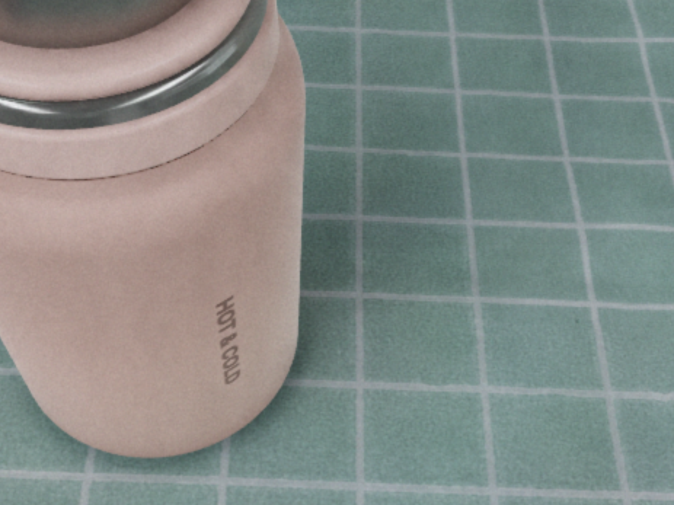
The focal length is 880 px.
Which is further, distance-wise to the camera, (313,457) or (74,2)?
(313,457)

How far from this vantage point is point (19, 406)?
319mm

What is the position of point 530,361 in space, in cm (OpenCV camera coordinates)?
(7.5, 4.2, 34.1)

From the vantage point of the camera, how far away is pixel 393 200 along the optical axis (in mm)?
383

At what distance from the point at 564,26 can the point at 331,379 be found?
23.3 centimetres

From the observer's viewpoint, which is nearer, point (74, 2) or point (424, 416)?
point (74, 2)

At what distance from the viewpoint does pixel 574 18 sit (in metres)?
0.46

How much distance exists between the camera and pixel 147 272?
0.21 metres

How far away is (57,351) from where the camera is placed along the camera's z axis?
0.25 m

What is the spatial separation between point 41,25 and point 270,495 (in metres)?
0.19

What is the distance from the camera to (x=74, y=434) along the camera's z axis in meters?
0.30

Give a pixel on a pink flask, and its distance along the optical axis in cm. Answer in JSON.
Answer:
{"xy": [89, 172], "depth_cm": 18.9}

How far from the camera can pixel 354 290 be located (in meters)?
0.35

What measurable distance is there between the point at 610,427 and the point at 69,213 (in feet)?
0.73

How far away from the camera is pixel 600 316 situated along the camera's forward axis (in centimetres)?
35.4

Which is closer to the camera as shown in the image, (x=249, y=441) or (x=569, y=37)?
(x=249, y=441)

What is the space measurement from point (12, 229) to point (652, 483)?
23.8 cm

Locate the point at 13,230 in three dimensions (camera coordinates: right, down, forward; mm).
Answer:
(-74, -5, 199)
